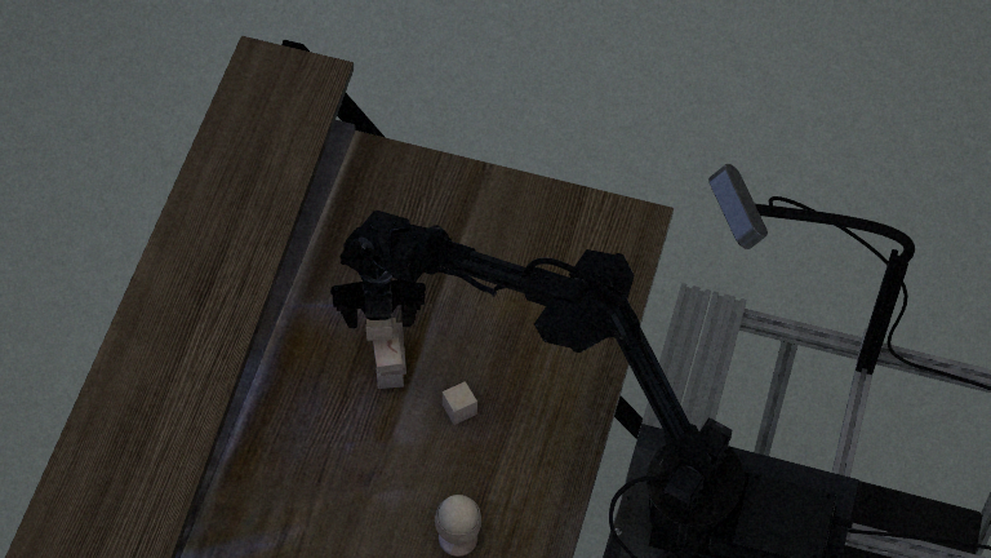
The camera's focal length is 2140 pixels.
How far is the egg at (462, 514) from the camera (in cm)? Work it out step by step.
True span ~ 4.2 cm
Edges: (438, 514), (478, 514)
Span in pixels = 478 - 438 = 40 px
Depth = focal length * true span / span in pixels = 2140 * 4.2 / 40 = 224.7 cm
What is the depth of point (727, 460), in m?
2.277
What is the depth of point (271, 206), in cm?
239.9
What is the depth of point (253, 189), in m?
2.411
